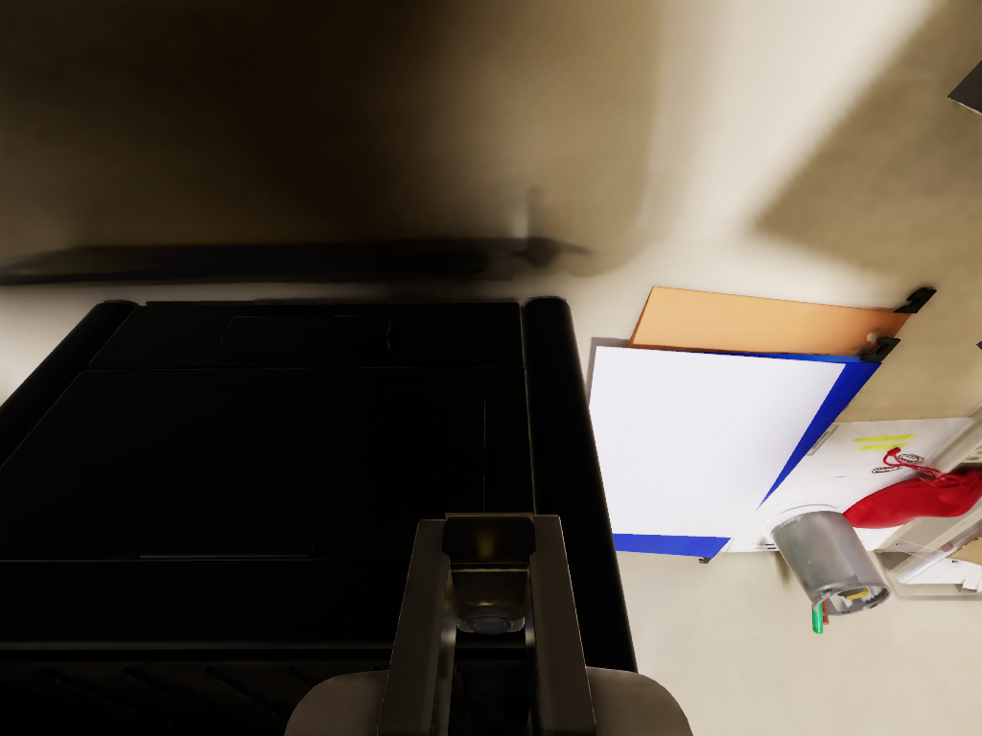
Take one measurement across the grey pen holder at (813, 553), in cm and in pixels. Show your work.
True span ≈ 8.7 cm
Edge pixels: (798, 582), (862, 544)
Apparent span = √((862 - 798)² + (582 - 544)²) = 74 px
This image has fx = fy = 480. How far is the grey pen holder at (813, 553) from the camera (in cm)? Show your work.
Distance = focal length × true span / apparent span = 480 × 8.7 / 74 = 56.4 cm
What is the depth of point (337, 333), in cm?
31.9
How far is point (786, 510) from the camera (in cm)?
60.4
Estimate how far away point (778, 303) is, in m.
0.373
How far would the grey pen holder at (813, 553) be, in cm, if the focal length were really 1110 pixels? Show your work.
Distance = focal length × true span / apparent span = 1110 × 8.7 / 74 = 130.5 cm
